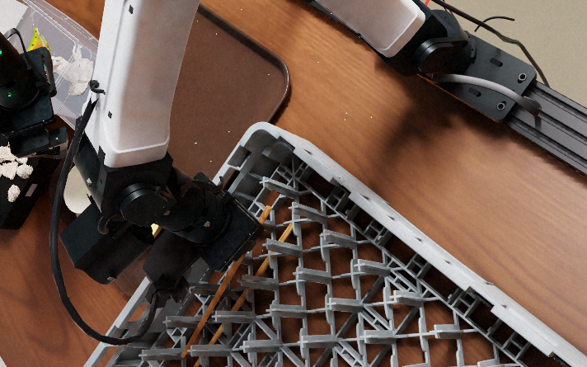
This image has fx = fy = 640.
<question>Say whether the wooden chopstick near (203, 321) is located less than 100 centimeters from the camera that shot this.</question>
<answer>yes</answer>
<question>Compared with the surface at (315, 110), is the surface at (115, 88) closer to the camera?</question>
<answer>yes</answer>
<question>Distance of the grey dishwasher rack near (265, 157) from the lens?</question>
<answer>It's roughly 84.0 centimeters from the lens.</answer>
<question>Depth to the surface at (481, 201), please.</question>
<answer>Somewhere near 73.0 centimeters.</answer>
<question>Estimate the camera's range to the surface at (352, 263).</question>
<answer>Roughly 76.2 centimeters.</answer>
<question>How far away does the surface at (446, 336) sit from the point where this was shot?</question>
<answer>It's roughly 65.6 centimeters from the lens.</answer>
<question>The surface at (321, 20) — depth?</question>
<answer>It's 88.7 centimeters away.</answer>
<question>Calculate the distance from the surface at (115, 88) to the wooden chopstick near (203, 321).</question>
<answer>Around 42.2 centimeters.</answer>
